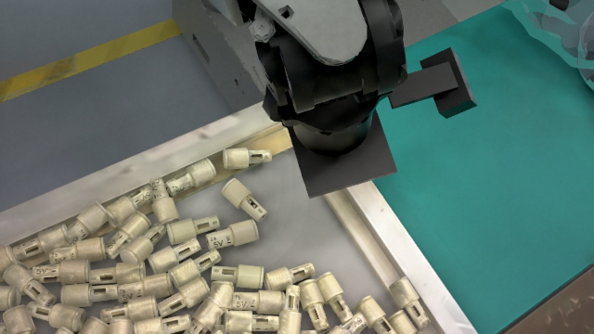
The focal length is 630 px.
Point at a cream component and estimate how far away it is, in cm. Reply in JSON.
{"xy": [184, 180], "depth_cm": 57.1}
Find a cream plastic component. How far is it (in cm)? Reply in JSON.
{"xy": [222, 237], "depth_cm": 55.8}
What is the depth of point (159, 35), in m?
1.558
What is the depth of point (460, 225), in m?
0.625
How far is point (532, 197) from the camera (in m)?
0.653
